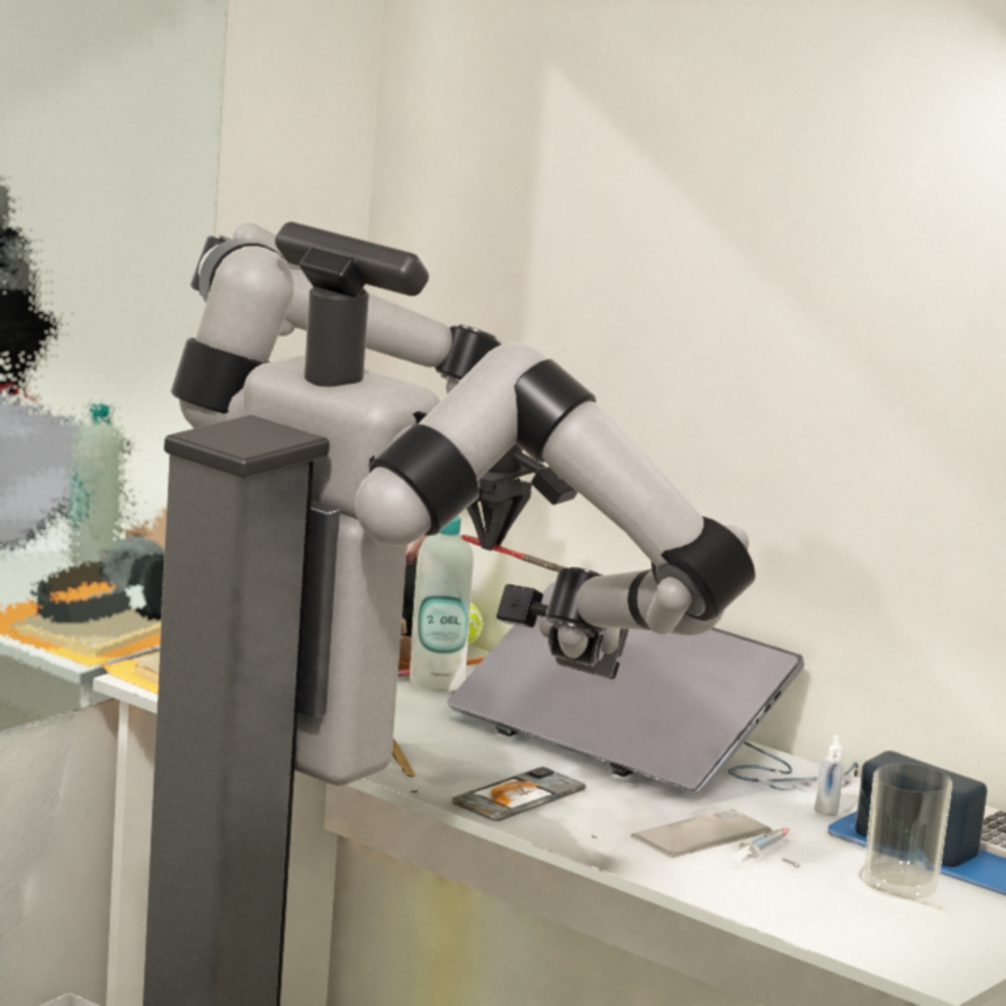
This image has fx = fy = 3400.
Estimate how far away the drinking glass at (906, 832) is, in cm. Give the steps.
Real size ≈ 14.7 cm
Edges: (898, 898), (915, 763)
Size in the image = sqrt((915 - 898)^2 + (898 - 763)^2) = 136 px
Distance = focal length * real size / size in the image = 3400 * 14.7 / 136 = 367.5 cm
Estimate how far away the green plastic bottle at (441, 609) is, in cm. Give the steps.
Real size ≈ 19.4 cm
Edges: (435, 691), (447, 534)
Size in the image = sqrt((447 - 435)^2 + (691 - 534)^2) = 157 px
Distance = focal length * real size / size in the image = 3400 * 19.4 / 157 = 420.1 cm
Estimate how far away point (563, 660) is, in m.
3.744
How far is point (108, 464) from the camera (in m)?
4.006
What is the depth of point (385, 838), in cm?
437.6
